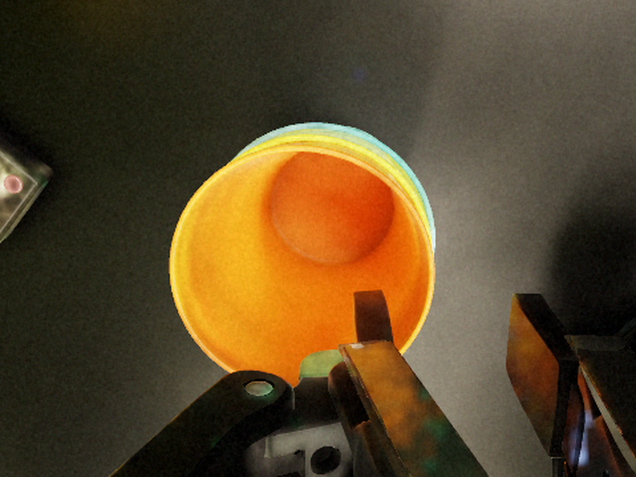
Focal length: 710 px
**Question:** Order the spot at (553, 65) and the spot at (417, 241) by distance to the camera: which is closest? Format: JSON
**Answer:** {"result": "spot at (417, 241)"}

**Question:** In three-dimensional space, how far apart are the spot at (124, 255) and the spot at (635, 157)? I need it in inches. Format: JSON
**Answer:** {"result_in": 9}

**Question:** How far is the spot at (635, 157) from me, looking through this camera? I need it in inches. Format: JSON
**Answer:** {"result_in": 12}

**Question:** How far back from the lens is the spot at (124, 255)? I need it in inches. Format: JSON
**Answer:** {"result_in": 14}

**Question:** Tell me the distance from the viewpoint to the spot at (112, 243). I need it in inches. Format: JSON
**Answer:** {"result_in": 14}

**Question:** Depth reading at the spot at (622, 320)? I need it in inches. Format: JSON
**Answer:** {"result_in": 13}

